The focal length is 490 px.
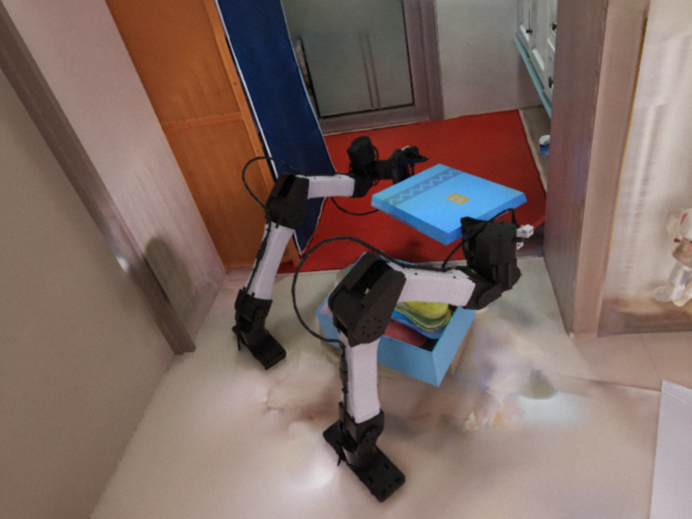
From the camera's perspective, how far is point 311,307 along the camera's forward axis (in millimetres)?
1432

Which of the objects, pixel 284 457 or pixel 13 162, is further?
pixel 284 457

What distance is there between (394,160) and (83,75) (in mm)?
762

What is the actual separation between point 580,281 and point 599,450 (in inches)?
13.35

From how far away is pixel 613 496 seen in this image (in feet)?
2.893

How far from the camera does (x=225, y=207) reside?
4.918ft

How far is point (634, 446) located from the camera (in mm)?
942

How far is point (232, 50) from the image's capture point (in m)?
1.197

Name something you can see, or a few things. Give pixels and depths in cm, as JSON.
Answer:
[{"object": "brownish doorway casing", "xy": [582, 43], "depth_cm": 87.7}, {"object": "light blue shoebox lid", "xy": [429, 190], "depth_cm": 124.0}]

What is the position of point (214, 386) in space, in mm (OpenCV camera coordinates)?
(-337, 325, 1269)

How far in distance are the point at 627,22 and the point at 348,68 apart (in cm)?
158.2

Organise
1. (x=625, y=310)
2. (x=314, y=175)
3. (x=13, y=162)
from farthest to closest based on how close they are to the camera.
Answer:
1. (x=314, y=175)
2. (x=625, y=310)
3. (x=13, y=162)

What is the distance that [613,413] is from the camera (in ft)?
3.290

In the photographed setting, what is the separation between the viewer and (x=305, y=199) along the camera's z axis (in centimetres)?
124.0

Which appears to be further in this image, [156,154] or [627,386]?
[156,154]

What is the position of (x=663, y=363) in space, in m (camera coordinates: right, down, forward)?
(0.686, 0.225, 1.068)

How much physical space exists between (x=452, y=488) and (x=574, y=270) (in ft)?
1.710

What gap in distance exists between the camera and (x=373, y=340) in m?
0.796
